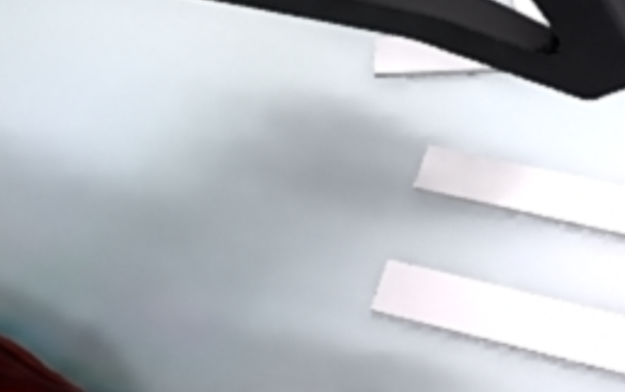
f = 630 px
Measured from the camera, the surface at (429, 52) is 22 centimeters away.
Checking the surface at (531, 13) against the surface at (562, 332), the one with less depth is the surface at (562, 332).
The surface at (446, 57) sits 21 centimeters from the camera.
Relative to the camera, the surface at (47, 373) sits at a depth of 19 centimeters.
